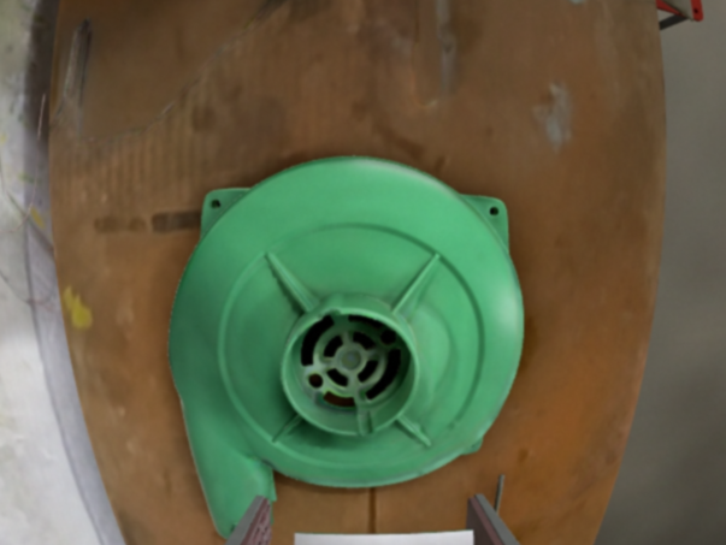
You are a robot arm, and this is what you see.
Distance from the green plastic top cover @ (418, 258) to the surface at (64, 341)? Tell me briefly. Approximately 31.5 cm.
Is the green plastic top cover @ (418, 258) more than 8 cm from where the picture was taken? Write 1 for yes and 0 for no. 1
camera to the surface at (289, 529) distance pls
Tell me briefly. 25.1 cm from the camera.
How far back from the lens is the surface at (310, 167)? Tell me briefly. The depth is 19.3 cm.
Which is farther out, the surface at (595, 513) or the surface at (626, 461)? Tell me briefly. The surface at (626, 461) is farther.
